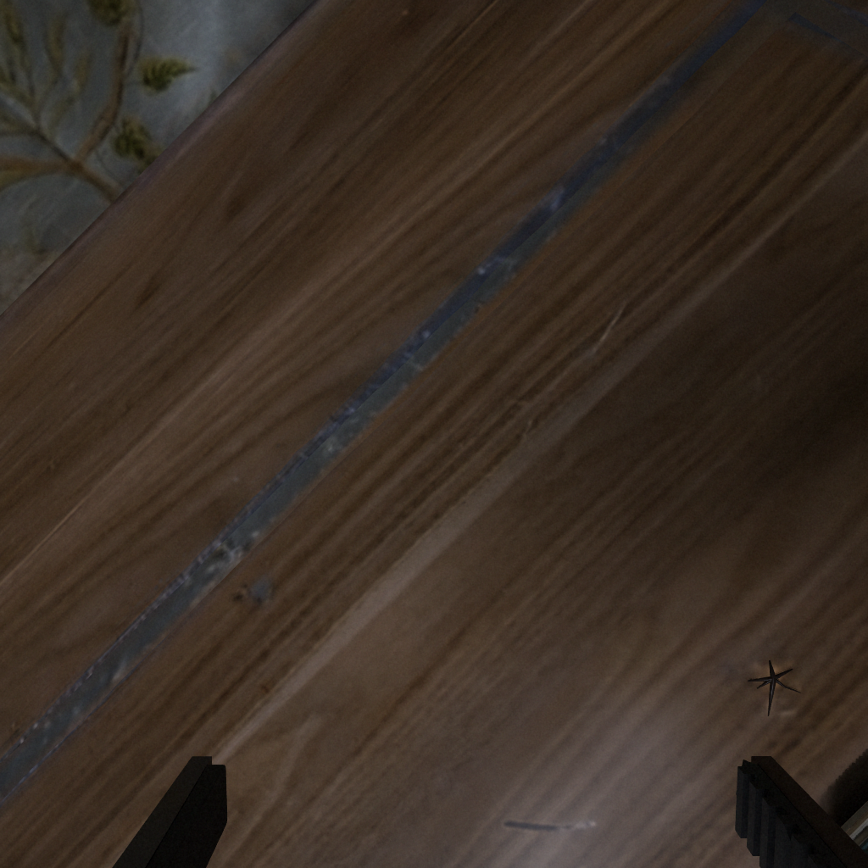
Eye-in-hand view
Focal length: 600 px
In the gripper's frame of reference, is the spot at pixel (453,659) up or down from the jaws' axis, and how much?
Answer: down 53 millimetres
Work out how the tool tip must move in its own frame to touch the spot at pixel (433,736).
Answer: left 9 millimetres, down 85 millimetres, forward 156 millimetres
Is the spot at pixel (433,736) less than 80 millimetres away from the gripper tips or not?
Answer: no
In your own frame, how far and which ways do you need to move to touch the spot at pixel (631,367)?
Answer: right 87 millimetres, up 82 millimetres, forward 188 millimetres
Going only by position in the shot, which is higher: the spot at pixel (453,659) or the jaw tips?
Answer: the spot at pixel (453,659)
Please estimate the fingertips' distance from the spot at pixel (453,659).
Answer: ~173 millimetres
